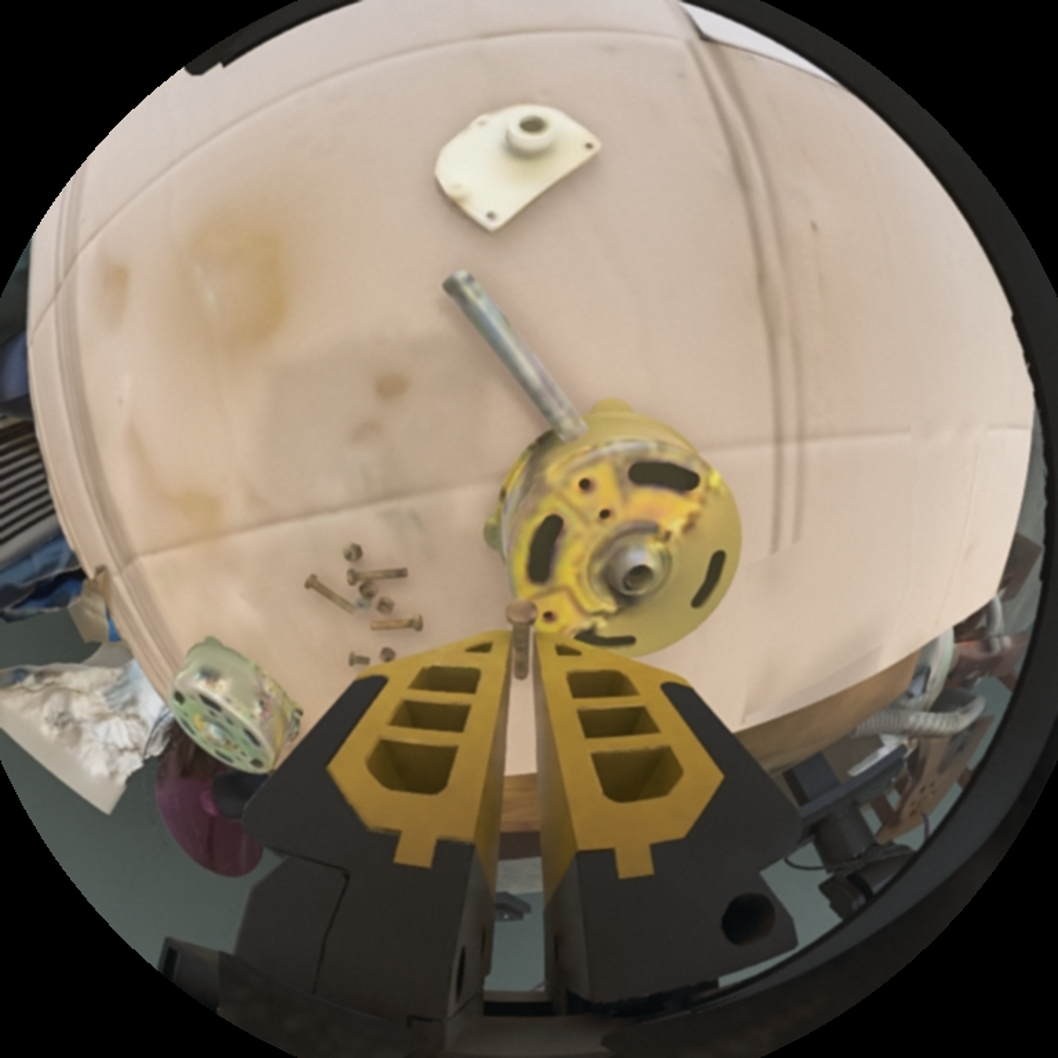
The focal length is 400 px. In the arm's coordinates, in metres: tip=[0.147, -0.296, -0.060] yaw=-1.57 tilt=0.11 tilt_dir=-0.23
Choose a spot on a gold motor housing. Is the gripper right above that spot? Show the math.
Gold motor housing: pixel (593, 576)
Spot straight below the gripper: (519, 591)
Gap right in the picture ≈ 0.021 m
Gap up in the picture ≈ 0.006 m
Picture right, in the arm's axes = (cos(yaw), sin(yaw)) = (cos(-1.57), sin(-1.57)) = (0.001, -1.000)
Picture up, in the arm's axes = (-sin(yaw), cos(yaw)) = (1.000, 0.001)
Move = gap right · picture right + gap up · picture up = 0.021 · (0.001, -1.000) + 0.006 · (1.000, 0.001) = (0.006, -0.021) m
Goal = tip + move = (0.147, -0.296) + (0.006, -0.021) = (0.153, -0.317) m
Distance to move = √(0.006² + (-0.021)²) = 0.022 m
Lined up (within 0.02 m)? 0.022 ≥ 0.02, so no
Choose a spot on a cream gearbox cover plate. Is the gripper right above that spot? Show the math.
Cream gearbox cover plate: pixel (522, 145)
Spot straight below the gripper: (519, 591)
Gap right in the picture ≈ -0.003 m
Gap up in the picture ≈ 0.139 m
Picture right, in the arm's axes = (cos(yaw), sin(yaw)) = (cos(-1.57), sin(-1.57)) = (0.001, -1.000)
Picture up, in the arm's axes = (-sin(yaw), cos(yaw)) = (1.000, 0.001)
Move = gap right · picture right + gap up · picture up = -0.003 · (0.001, -1.000) + 0.139 · (1.000, 0.001) = (0.139, 0.003) m
Goal = tip + move = (0.147, -0.296) + (0.139, 0.003) = (0.286, -0.293) m
Distance to move = √(0.139² + 0.003²) = 0.139 m
Lined up (within 0.02 m)? 0.139 ≥ 0.02, so no
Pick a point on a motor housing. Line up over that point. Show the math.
Motor housing: pixel (259, 726)
Spot straight below the gripper: (519, 591)
Gap right in the picture ≈ -0.130 m
Gap up in the picture ≈ -0.092 m
Picture right, in the arm's axes = (cos(yaw), sin(yaw)) = (cos(-1.57), sin(-1.57)) = (0.001, -1.000)
Picture up, in the arm's axes = (-sin(yaw), cos(yaw)) = (1.000, 0.001)
Move = gap right · picture right + gap up · picture up = -0.130 · (0.001, -1.000) + (-0.092) · (1.000, 0.001) = (-0.092, 0.130) m
Goal = tip + move = (0.147, -0.296) + (-0.092, 0.130) = (0.055, -0.166) m
Distance to move = √((-0.092)² + 0.130²) = 0.159 m
Lined up already (within 0.02 m)? 0.159 ≥ 0.02, so no
